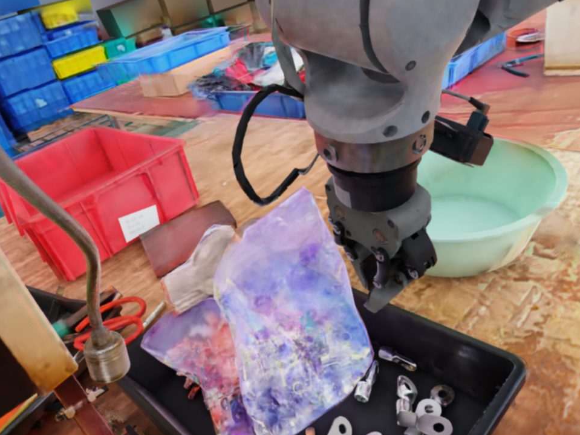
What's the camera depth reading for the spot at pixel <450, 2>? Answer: About 0.209 m.
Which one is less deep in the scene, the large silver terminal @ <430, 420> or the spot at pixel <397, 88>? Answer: The spot at pixel <397, 88>.
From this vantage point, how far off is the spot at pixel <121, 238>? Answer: About 0.836 m.
